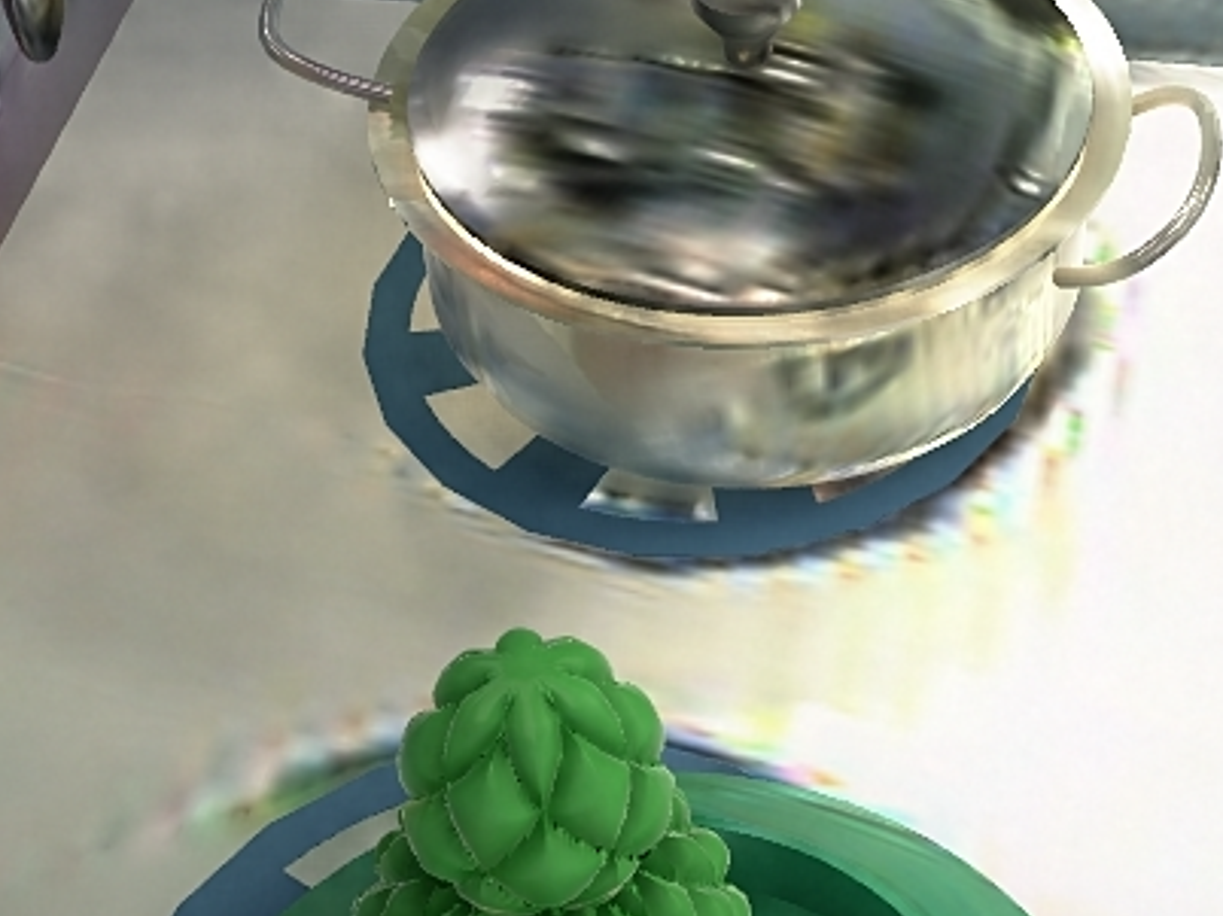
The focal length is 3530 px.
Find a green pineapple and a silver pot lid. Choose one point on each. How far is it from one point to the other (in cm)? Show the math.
Green pineapple: pixel (533, 877), depth ≈ 33.2 cm
Silver pot lid: pixel (789, 50), depth ≈ 46.7 cm
Difference across the image ≈ 8.3 cm
Depth difference = 46.7 - 33.2 = 13.5 cm
Total distance = √(difference across the image² + depth difference²) = √(8.3² + 13.5²) = 15.8 cm
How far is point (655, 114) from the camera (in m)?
0.46
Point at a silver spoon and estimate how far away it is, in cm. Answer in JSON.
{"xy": [34, 7], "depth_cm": 47.2}
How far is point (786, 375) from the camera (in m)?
0.44
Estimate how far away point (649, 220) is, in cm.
44.3
